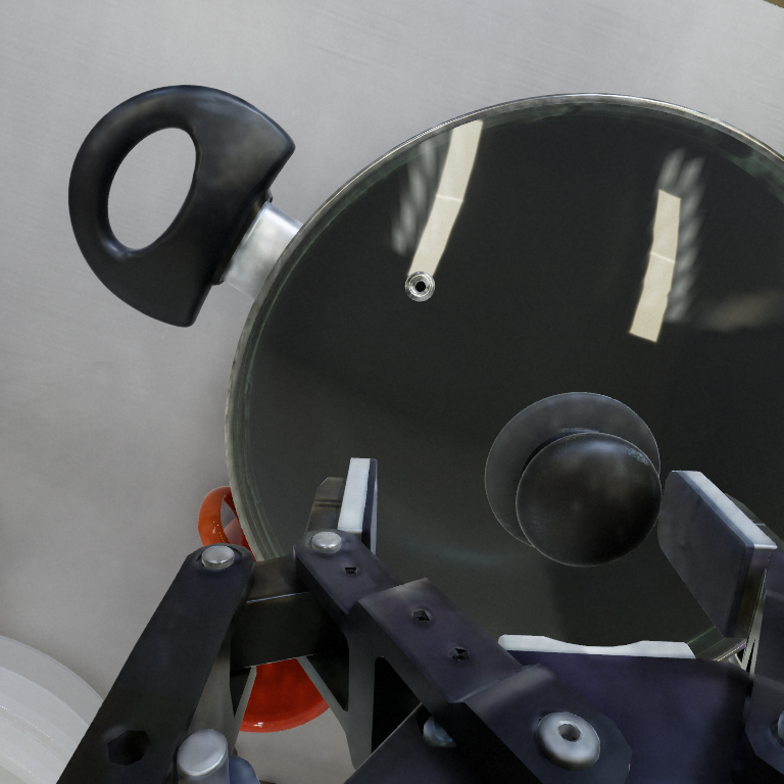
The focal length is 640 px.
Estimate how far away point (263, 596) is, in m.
0.11
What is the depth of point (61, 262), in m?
0.33
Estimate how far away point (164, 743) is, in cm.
7.5
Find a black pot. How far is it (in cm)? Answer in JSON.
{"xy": [165, 290], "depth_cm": 22.4}
